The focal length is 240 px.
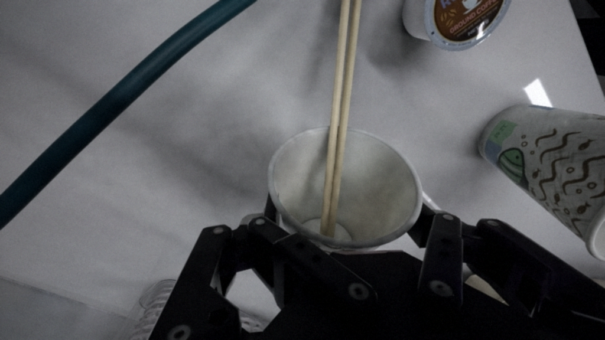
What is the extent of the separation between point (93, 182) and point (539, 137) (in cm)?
38.3

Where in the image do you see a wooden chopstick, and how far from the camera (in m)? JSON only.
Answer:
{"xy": [332, 205], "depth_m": 0.164}

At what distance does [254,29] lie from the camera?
17.4 centimetres

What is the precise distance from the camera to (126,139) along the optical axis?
8.29 inches

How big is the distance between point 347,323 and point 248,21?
0.191 m

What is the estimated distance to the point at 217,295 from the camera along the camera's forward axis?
0.241 ft

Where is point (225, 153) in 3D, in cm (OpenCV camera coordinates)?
(-7.3, -1.5, 22.3)

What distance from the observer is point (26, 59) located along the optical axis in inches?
6.92

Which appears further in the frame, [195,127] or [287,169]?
[195,127]

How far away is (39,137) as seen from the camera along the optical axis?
20.6cm

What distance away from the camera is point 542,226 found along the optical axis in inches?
11.73

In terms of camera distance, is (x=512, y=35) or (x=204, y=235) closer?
(x=204, y=235)

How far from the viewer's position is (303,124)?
213 mm

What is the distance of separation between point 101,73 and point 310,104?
16.5 centimetres

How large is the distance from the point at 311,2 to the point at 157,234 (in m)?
0.277

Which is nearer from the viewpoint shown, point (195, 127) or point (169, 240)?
point (195, 127)

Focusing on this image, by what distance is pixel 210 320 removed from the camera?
0.068 meters

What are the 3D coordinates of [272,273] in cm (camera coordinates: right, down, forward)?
(-1.4, 4.9, 11.2)
